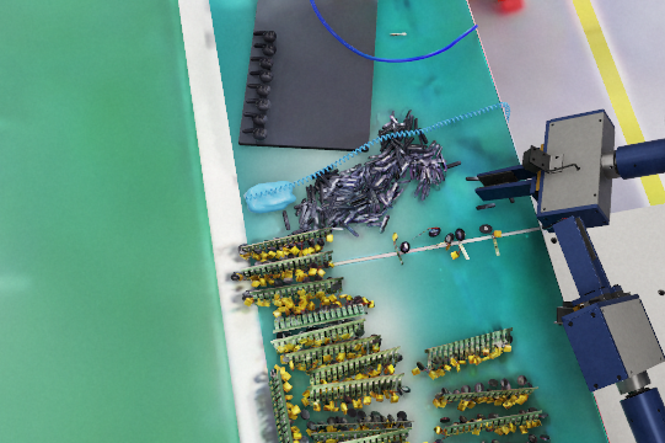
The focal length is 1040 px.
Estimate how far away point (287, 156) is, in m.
1.470
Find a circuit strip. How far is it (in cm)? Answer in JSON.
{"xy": [323, 233], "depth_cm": 138.5}
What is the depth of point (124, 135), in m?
1.473
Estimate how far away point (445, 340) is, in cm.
134.6
